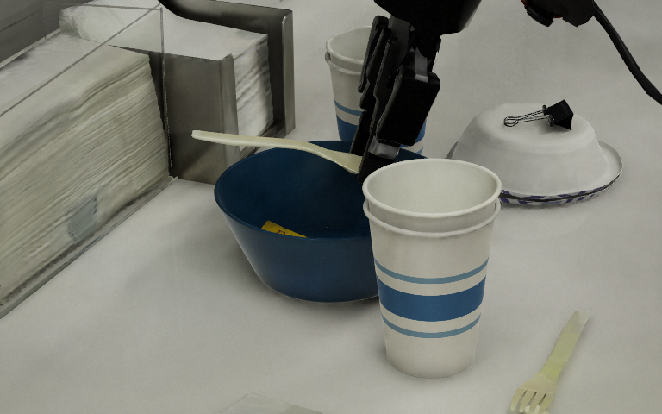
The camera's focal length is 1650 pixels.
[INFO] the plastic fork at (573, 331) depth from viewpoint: 1.14 m
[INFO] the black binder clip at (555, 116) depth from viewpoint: 1.37 m
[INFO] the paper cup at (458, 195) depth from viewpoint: 1.11 m
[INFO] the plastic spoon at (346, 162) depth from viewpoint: 1.21 m
